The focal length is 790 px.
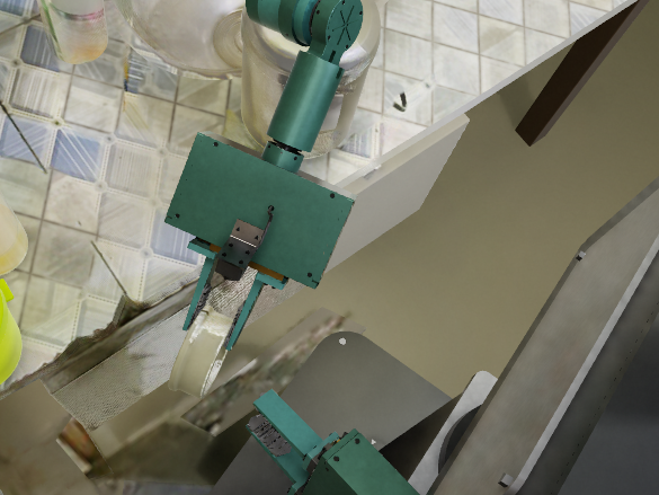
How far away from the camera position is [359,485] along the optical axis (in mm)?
674

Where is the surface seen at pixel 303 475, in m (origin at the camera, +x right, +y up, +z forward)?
(-0.025, -0.222, 0.772)

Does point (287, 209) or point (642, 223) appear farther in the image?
point (287, 209)

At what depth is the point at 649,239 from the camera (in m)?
0.449

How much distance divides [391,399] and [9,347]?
777mm

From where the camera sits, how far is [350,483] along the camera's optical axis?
2.210 feet

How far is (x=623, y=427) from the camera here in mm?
339

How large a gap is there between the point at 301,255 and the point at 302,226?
0.026 meters

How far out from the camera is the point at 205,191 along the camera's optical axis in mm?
701

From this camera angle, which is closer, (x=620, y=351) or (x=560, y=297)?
(x=620, y=351)

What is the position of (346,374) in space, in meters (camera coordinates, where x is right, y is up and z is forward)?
(0.030, -0.229, 1.426)

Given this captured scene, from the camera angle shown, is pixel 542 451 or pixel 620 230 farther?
pixel 620 230

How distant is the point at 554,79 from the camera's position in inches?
73.45

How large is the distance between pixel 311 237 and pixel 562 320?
249 mm

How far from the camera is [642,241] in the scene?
46.0cm

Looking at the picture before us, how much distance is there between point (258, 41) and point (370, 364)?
2.507 feet

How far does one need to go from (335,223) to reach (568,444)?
370 mm

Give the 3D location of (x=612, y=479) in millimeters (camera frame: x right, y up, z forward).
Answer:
(117, -96, 330)

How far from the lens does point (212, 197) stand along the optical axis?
70.2 centimetres

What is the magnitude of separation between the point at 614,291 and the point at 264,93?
0.529 meters

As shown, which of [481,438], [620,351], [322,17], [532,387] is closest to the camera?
[620,351]

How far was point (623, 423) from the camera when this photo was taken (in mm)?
339

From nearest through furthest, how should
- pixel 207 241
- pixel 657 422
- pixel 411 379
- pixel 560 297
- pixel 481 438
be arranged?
pixel 657 422 < pixel 481 438 < pixel 560 297 < pixel 207 241 < pixel 411 379
